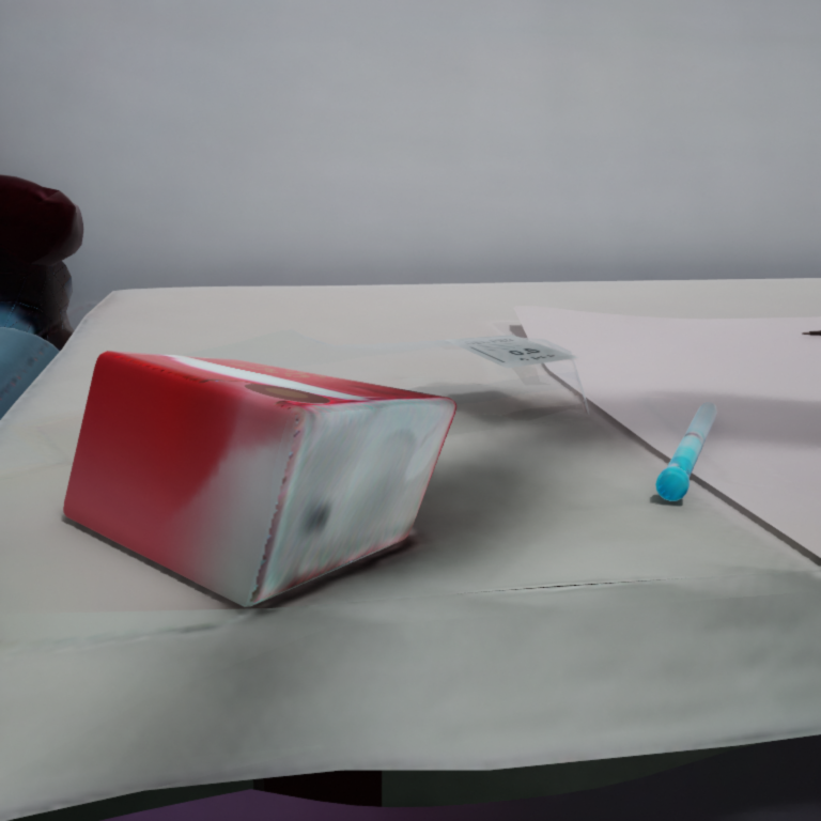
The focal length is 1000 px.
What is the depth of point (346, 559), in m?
0.359
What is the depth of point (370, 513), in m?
0.359
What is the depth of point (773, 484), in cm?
45.1
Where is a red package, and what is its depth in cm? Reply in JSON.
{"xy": [285, 499], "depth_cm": 31.9}
